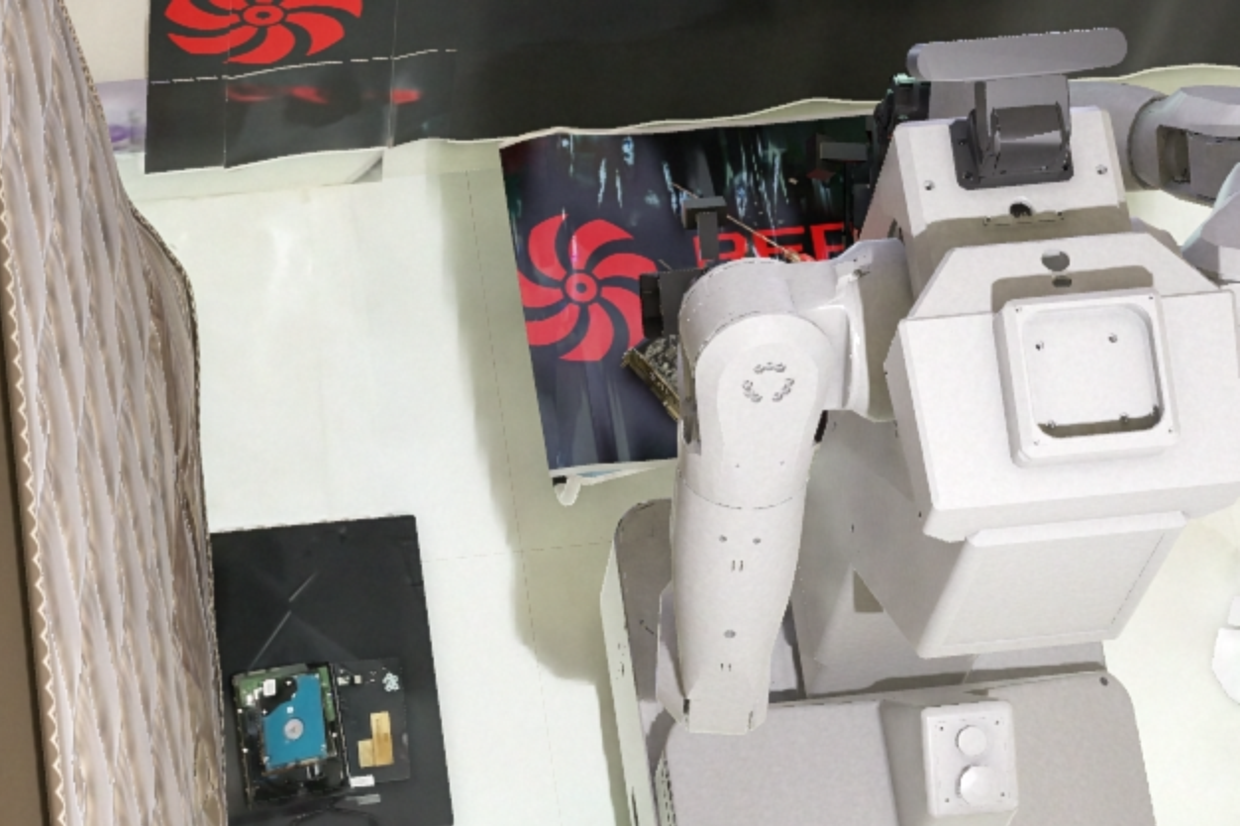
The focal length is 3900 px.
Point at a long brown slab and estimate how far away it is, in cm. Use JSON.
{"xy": [18, 506], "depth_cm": 303.5}
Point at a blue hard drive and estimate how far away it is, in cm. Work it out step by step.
Location: (302, 729)
Edges: (285, 677), (295, 781)
Size in pixels = sqrt((295 - 285)^2 + (781 - 677)^2) = 104 px
Actual size: about 11.9 cm
Distance from the camera = focal length * actual size / size in pixels = 3900 * 11.9 / 104 = 446.2 cm
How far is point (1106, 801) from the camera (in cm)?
391.3
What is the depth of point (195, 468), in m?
4.30
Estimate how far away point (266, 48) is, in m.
4.21
